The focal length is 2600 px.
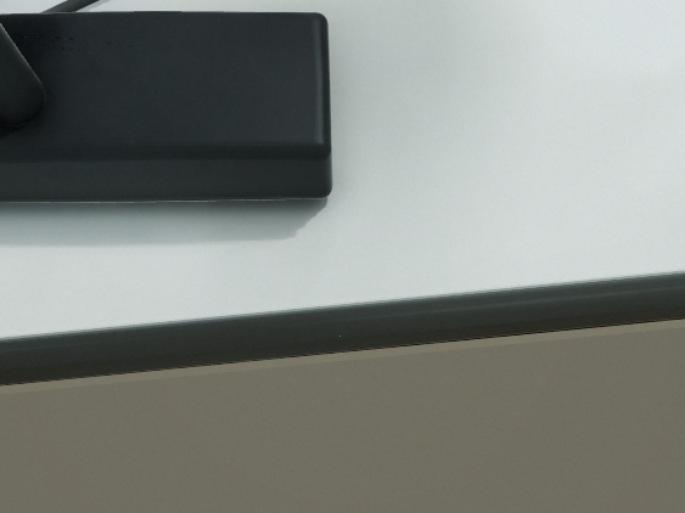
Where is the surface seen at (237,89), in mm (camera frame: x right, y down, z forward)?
(-32, -52, 806)

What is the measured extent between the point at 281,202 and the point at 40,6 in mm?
112

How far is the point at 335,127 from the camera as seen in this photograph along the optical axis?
0.838 metres

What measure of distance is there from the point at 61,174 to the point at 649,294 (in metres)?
0.188

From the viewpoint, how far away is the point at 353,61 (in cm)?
85.0

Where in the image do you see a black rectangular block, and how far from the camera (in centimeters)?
(232, 78), 80.8 centimeters

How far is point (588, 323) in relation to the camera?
0.830 meters

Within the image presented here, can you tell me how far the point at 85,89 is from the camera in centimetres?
80.6

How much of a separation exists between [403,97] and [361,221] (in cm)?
4.9

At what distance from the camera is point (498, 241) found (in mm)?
814

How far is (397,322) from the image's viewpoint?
32.16 inches

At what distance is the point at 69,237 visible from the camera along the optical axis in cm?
81.9

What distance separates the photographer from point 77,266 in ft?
2.669

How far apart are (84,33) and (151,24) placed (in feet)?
0.069

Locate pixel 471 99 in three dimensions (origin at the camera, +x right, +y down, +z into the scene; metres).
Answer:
(0.042, -0.051, 0.842)
